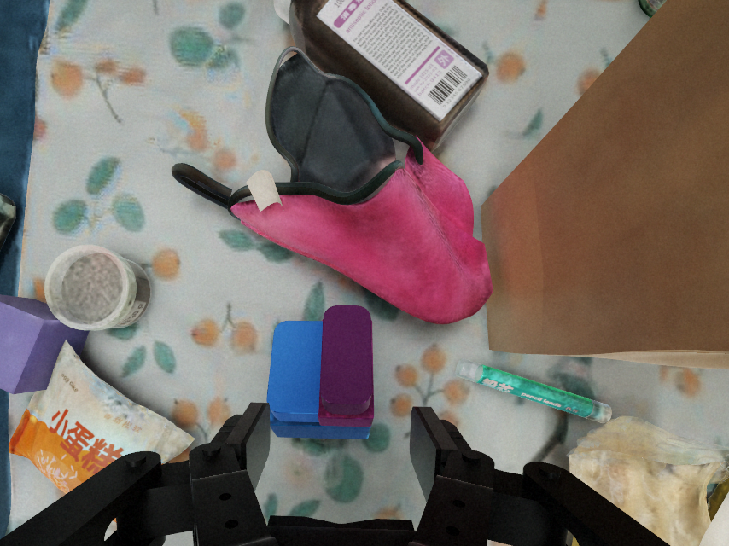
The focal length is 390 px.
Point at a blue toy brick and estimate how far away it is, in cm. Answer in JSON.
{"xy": [286, 396], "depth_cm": 22.2}
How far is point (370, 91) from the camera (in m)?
0.271
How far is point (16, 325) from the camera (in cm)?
25.2
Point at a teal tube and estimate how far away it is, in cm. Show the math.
Location: (574, 408)
Opposite edges: (456, 366), (592, 410)
Span in pixels = sqrt((592 - 456)^2 + (410 - 366)^2) = 143 px
Real span: about 9.7 cm
Distance from the camera = focal length * real span / span in pixels = 390 * 9.7 / 143 = 26.5 cm
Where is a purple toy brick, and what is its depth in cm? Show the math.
Location: (347, 339)
Opposite edges: (345, 305), (345, 426)
Span in pixels = 426 - 305 = 121 px
Real span: about 6.9 cm
Distance from the camera = focal length * real span / span in pixels = 390 * 6.9 / 121 = 22.2 cm
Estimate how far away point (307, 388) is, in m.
0.224
